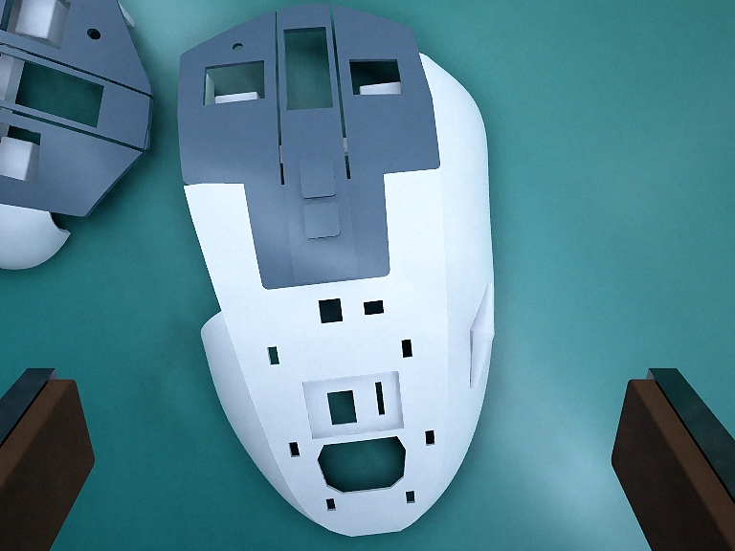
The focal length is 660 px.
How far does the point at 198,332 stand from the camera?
152 millimetres

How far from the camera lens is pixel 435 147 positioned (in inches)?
4.98

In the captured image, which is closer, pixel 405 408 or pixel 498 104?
pixel 405 408

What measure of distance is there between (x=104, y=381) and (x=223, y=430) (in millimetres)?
30

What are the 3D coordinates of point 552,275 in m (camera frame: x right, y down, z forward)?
(0.043, 0.000, 0.152)

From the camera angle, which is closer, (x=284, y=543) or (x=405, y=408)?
(x=405, y=408)

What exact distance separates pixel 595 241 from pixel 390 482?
0.073 m

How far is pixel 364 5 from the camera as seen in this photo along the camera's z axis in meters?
0.155

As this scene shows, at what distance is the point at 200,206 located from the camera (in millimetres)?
118

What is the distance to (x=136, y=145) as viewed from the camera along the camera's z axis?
14.3cm

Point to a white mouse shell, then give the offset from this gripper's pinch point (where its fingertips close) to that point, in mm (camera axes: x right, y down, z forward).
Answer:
(30, 191), offset (-68, -38, 46)

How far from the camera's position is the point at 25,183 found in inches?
5.33

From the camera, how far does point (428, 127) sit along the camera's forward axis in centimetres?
12.9

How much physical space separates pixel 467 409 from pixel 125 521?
0.083 meters

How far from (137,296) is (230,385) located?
1.60 inches

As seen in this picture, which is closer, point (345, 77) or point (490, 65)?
point (345, 77)

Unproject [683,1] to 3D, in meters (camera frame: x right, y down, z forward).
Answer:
(0.074, -0.065, 0.154)

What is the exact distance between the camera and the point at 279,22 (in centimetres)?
13.9
